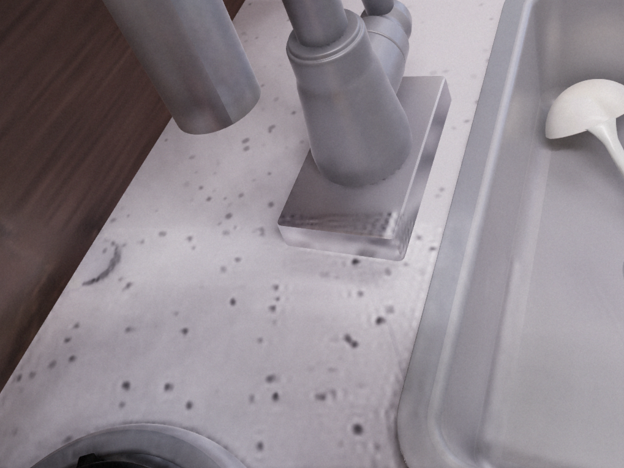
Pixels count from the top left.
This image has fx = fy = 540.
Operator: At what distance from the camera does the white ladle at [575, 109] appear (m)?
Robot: 0.275
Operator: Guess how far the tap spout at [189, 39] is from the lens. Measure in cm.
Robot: 9.0
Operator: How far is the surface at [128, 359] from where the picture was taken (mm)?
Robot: 229
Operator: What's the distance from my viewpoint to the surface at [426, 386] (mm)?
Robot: 180
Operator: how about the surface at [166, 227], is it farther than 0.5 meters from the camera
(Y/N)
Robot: N
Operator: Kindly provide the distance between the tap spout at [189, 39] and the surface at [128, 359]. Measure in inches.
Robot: 6.8
